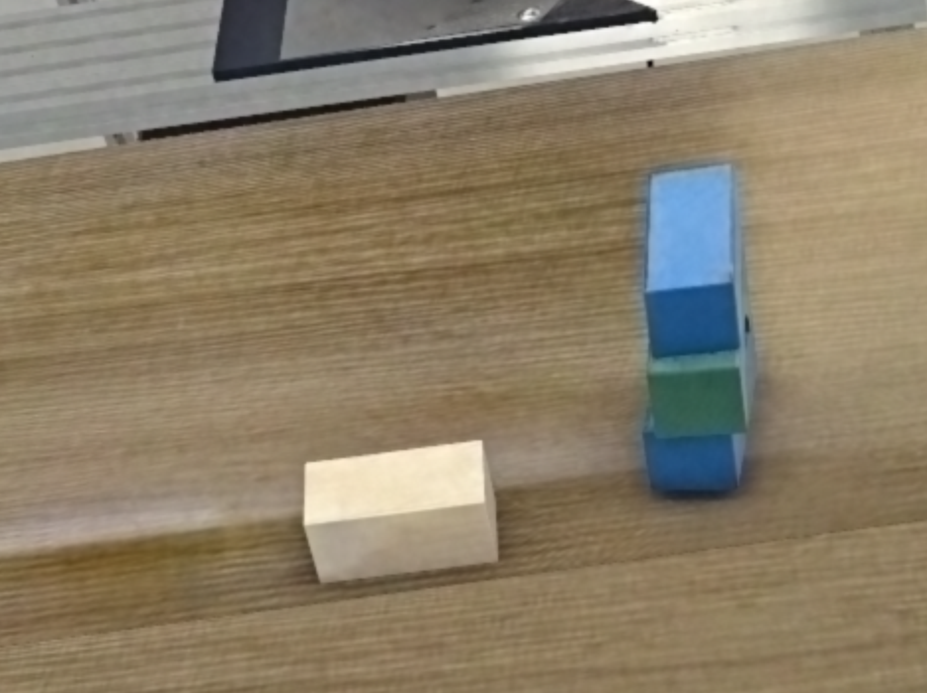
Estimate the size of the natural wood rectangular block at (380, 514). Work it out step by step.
Actual span ≈ 6.4 cm
Edge pixels: (304, 524), (495, 500)
Span in pixels = √((495 − 304)² + (524 − 500)²) = 193 px
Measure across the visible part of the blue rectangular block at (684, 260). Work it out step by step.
Actual span ≈ 3.1 cm
Edge pixels: (644, 260), (740, 260)
Span in pixels = 740 − 644 = 96 px
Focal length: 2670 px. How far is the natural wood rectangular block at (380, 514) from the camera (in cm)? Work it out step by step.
Depth = focal length × actual span / span in pixels = 2670 × 6.4 / 193 = 88.5 cm
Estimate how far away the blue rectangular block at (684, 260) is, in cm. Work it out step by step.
Depth = focal length × actual span / span in pixels = 2670 × 3.1 / 96 = 86.2 cm
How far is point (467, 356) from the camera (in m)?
0.972
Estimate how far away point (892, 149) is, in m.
1.009
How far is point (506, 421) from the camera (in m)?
0.942
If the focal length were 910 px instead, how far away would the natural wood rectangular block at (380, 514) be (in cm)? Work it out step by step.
Depth = focal length × actual span / span in pixels = 910 × 6.4 / 193 = 30.2 cm
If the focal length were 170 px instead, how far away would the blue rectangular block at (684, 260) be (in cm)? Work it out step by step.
Depth = focal length × actual span / span in pixels = 170 × 3.1 / 96 = 5.5 cm
